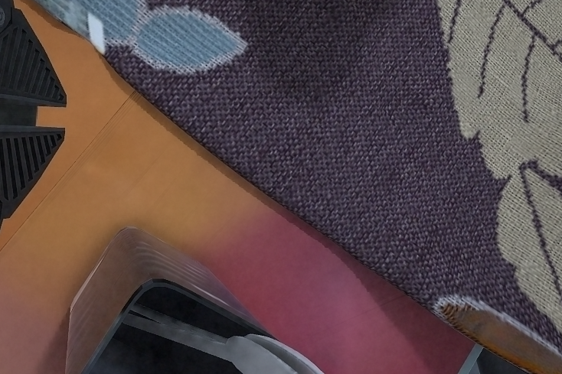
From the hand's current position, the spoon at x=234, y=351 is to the right.
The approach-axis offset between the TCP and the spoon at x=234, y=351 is 1.1 in.
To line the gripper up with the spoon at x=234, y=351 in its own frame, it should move 2.7 in to the right and 3.5 in down.
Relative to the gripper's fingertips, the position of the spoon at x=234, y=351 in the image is lower.
